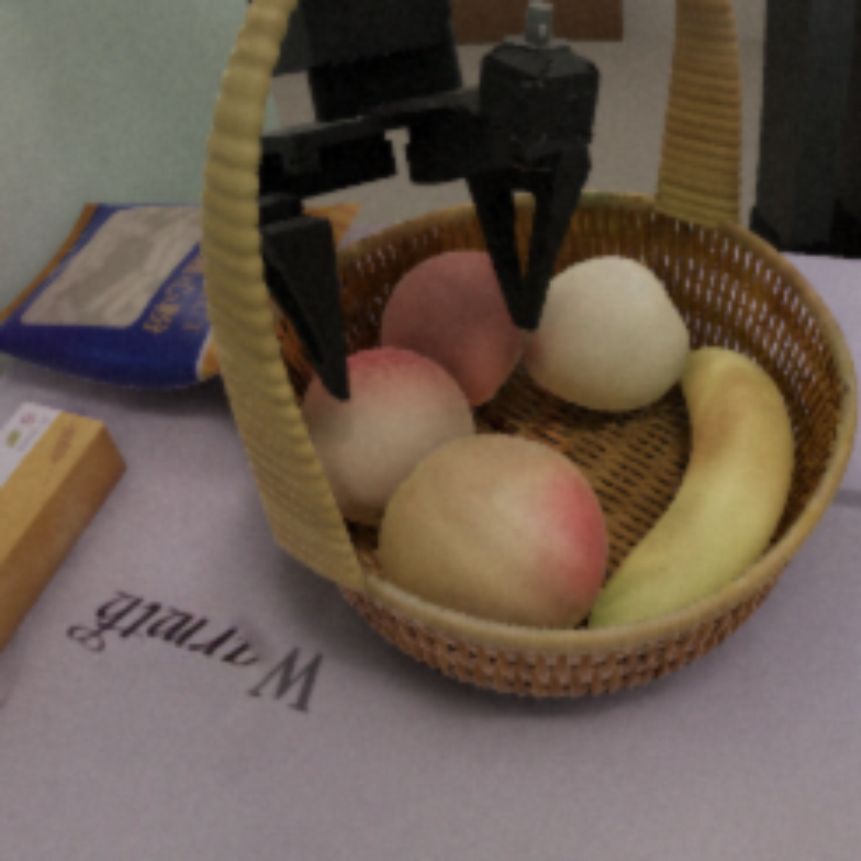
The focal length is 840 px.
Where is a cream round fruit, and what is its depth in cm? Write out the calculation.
Pixel: (621, 337)
Opposite edges: (573, 402), (648, 270)
Size in pixels = sqrt((648 - 573)^2 + (402 - 270)^2) = 152 px
Real size ≈ 7.1 cm
Depth = focal length * real size / size in pixels = 840 * 7.1 / 152 = 39.2 cm
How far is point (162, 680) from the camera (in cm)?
33.5
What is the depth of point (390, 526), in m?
0.297
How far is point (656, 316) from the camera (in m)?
0.367
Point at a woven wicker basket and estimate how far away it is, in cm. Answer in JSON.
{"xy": [327, 540], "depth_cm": 25.0}
